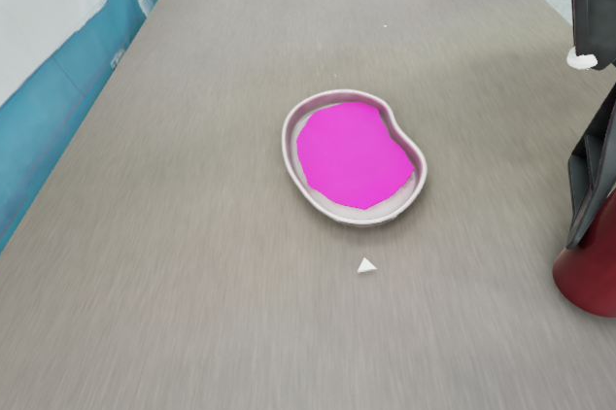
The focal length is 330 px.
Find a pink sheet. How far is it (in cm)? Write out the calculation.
Pixel: (375, 165)
Edge pixels: (308, 183), (387, 132)
Apparent span = √((387 - 308)² + (183 - 132)²) = 94 px
True span ≈ 10.5 cm
Distance from the camera = focal length × true span / apparent span = 330 × 10.5 / 94 = 36.9 cm
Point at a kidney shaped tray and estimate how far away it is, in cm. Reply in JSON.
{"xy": [384, 213], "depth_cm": 31.0}
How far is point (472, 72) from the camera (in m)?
0.408
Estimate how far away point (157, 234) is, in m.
0.352
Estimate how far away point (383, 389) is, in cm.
22.7
